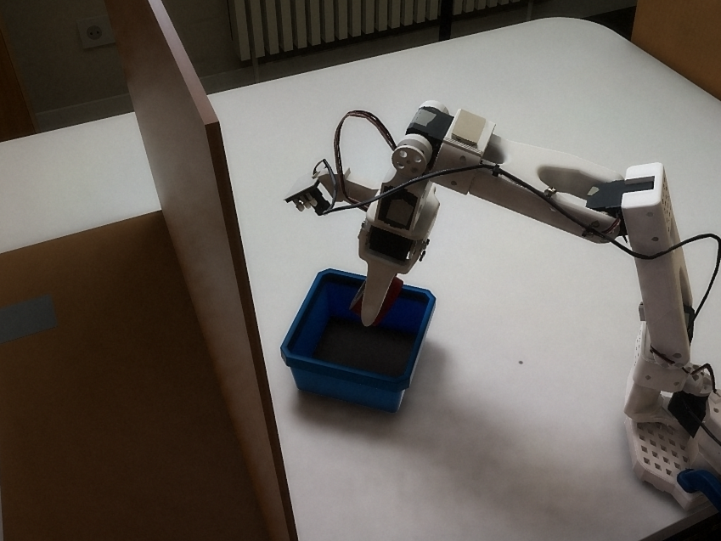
What is the depth value of the brown cardboard divider located at column 188, row 489? In centimetres, please.

61.3 cm.

Depth reading at the surface at column 191, row 309? In centimetres, please.

75.4 cm.

Estimate, in the real 3D scene, the distance from the brown cardboard divider located at column 188, row 489 to the surface at column 85, row 229. In centimetres, please.

36.0 cm.

How far apart, point to point, are the surface at column 192, row 37 and the surface at column 191, row 309? In centimetres, please.

171.3 cm.

